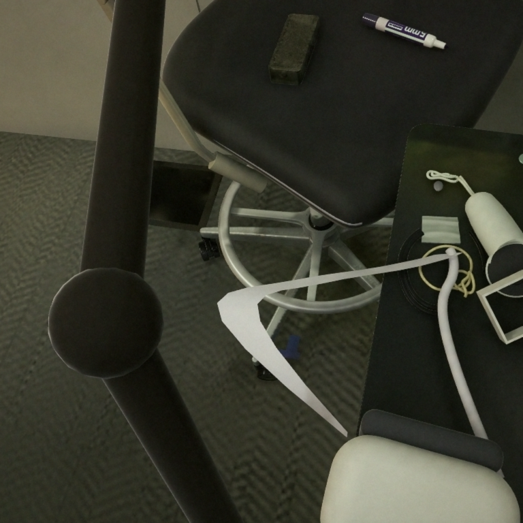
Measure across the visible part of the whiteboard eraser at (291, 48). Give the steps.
Actual size ≈ 5.6 cm
Endpoints: (277, 43), (311, 55)
Size in pixels = √((311 - 277)² + (55 - 43)²) = 36 px
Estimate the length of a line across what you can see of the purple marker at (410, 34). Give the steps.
Actual size ≈ 11.6 cm
Endpoints: (376, 22), (448, 47)
Size in pixels = √((448 - 376)² + (47 - 22)²) = 76 px
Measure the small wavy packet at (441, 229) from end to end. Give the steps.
Actual size ≈ 3.9 cm
Endpoints: (421, 229), (458, 230)
Size in pixels = √((458 - 421)² + (230 - 229)²) = 37 px
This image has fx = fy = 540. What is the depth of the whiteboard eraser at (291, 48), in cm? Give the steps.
Depth = focal length · actual size / size in pixels = 540 · 5.6 / 36 = 84.0 cm
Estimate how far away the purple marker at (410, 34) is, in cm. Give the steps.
Depth = focal length · actual size / size in pixels = 540 · 11.6 / 76 = 82.4 cm
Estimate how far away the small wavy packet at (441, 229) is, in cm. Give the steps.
Depth = focal length · actual size / size in pixels = 540 · 3.9 / 37 = 56.9 cm
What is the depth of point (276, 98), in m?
0.805
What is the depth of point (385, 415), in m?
0.430
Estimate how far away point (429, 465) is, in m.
0.397
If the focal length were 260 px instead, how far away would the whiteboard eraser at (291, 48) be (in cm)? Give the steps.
Depth = focal length · actual size / size in pixels = 260 · 5.6 / 36 = 40.4 cm
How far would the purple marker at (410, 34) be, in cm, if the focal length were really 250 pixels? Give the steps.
Depth = focal length · actual size / size in pixels = 250 · 11.6 / 76 = 38.2 cm
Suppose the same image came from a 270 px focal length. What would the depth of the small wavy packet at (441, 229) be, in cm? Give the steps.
Depth = focal length · actual size / size in pixels = 270 · 3.9 / 37 = 28.5 cm
